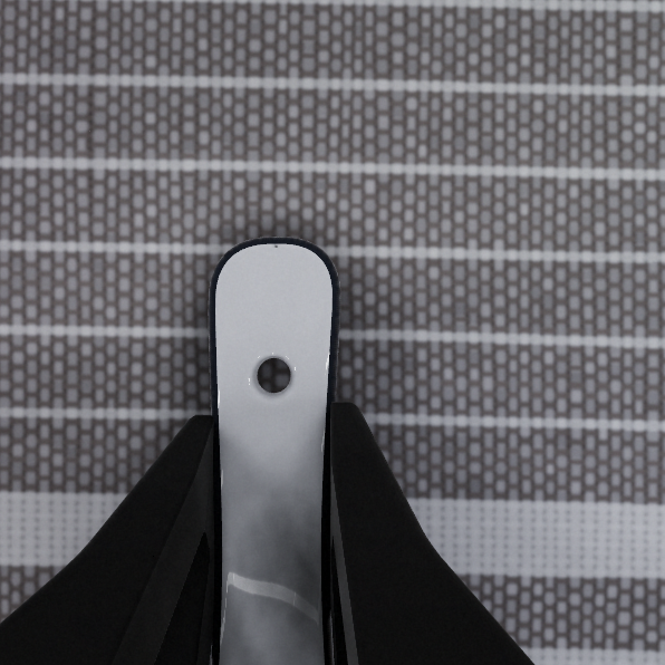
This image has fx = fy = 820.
[request] Looking at this photo, what's the depth of the spot at column 52, row 75? [cm] Answer in JSON.
[reply] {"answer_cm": 12.4}
[request] How much farther than the spot at column 161, row 632 is the spot at column 385, row 396 from the camera? [cm] Answer in JSON.
[reply] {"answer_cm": 4.9}
[request] How far is the spot at column 642, row 658 from where the picture was taken? [cm] Answer in JSON.
[reply] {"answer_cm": 12.6}
[request] Please report the distance between the lens and the spot at column 622, row 411. [cm] Answer in JSON.
[reply] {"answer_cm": 12.6}
[request] Along the viewing direction, how far away is the spot at column 148, row 60? [cm] Answer in JSON.
[reply] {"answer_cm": 12.4}
[request] Along the viewing direction, how far away is the spot at column 652, row 509? [cm] Answer in JSON.
[reply] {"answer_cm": 12.6}
[request] how far between the spot at column 161, row 632 and the spot at column 52, row 75
[cm] Answer in JSON.
[reply] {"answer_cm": 8.7}
[request] How far is the spot at column 652, row 509 away from the spot at column 148, row 60? [cm] Answer in JSON.
[reply] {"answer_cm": 10.3}
